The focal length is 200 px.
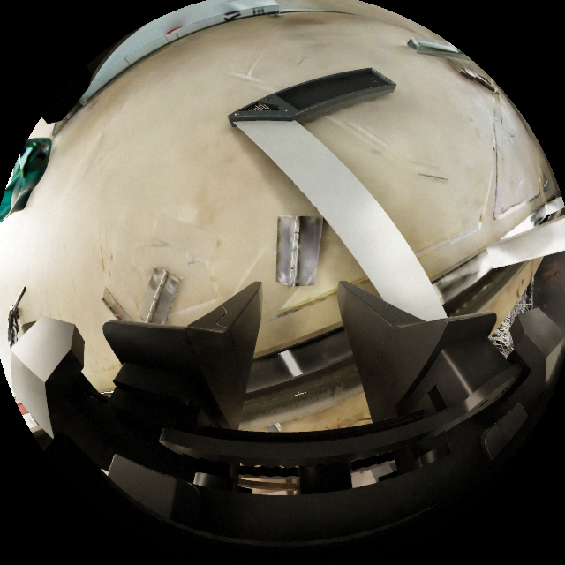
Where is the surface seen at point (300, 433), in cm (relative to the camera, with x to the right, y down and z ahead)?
(0.4, 3.6, 3.8)

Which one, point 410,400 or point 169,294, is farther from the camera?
point 169,294

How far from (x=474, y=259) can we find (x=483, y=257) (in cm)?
1.7

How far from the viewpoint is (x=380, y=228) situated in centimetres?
12.1

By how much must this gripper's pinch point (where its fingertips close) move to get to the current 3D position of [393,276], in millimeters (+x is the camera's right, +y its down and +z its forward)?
(63, -8, 9)

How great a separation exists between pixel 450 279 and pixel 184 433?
0.189m

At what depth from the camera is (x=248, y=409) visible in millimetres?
121

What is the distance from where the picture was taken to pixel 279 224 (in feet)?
0.472

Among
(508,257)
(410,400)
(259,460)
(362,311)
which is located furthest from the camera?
(508,257)

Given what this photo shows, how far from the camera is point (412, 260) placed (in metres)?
0.119

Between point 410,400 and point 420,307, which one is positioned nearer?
point 410,400

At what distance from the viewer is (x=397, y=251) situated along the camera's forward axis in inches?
4.71

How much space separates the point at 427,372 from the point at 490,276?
19.8 centimetres

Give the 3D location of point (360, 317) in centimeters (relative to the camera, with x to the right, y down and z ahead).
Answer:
(3.3, 1.5, 8.0)

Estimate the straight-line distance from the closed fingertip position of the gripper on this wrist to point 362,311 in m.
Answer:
0.040

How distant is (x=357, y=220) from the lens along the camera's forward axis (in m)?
0.122

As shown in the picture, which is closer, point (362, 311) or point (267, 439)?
point (267, 439)

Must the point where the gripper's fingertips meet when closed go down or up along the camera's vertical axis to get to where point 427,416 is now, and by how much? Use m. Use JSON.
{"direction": "down", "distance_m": 0.032}

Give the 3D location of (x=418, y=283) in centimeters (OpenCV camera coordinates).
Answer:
(9.5, 0.1, 11.8)

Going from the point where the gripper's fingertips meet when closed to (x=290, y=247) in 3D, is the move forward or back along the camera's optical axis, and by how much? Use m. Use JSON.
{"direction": "forward", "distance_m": 0.035}

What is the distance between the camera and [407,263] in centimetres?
11.9

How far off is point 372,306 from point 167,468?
83mm

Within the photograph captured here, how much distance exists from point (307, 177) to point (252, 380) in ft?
0.475

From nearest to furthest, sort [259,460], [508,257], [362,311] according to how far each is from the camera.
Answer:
[259,460] < [362,311] < [508,257]

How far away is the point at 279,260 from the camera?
0.478 feet

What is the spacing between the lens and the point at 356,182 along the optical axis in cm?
12.3

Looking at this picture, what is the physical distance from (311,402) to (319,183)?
15.0 centimetres
